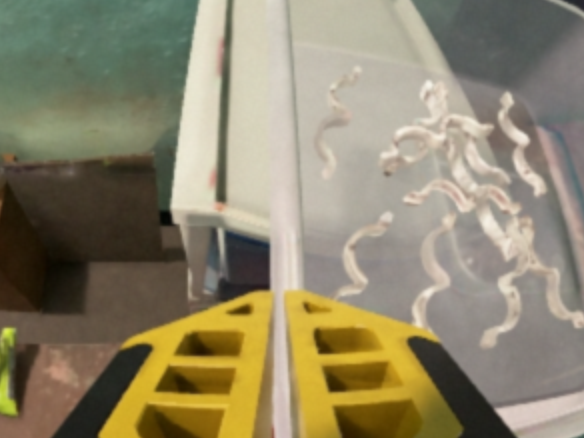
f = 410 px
Query: Does the ray from the fingers go within 50 mm of the wavy white strip at (469, 205)? Answer in JSON.
Result: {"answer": false}
Query: How far in front of the tool tip does the wavy white strip at (469, 205) sit along the gripper's axis, ignoring sideways offset? In millimetres, please. Answer in JSON.
Result: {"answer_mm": 103}
